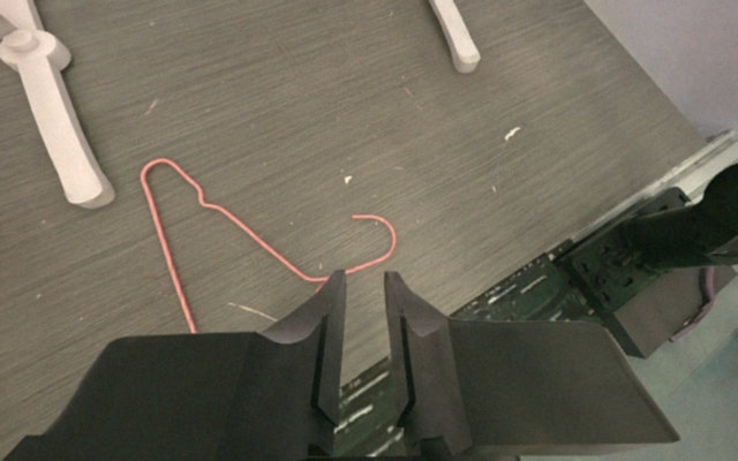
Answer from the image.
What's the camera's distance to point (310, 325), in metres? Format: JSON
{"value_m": 0.074}
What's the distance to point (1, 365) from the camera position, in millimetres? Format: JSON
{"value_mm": 224}
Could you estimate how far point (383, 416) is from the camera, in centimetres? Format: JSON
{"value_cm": 24.6}
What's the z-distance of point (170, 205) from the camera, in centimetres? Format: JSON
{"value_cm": 27.3}
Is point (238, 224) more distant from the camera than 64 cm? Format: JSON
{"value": false}
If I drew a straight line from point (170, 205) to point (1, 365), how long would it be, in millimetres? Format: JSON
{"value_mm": 187}
